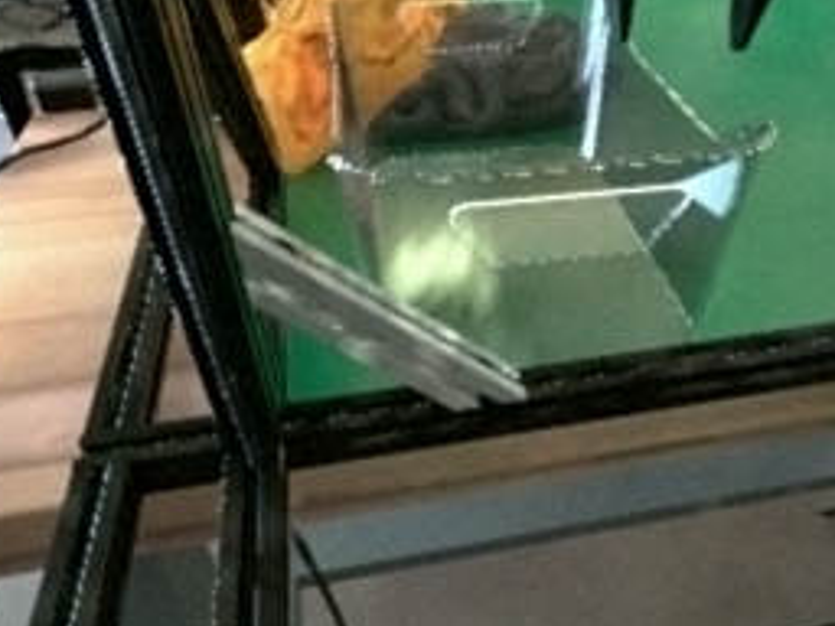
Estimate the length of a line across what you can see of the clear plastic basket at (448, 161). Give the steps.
Actual span: about 15.3 cm
Opposite edges: (333, 171), (759, 171)
Span in pixels = 759 - 333 = 426 px
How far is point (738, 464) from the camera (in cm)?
103.9
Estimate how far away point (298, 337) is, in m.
0.35
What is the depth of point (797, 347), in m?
0.32
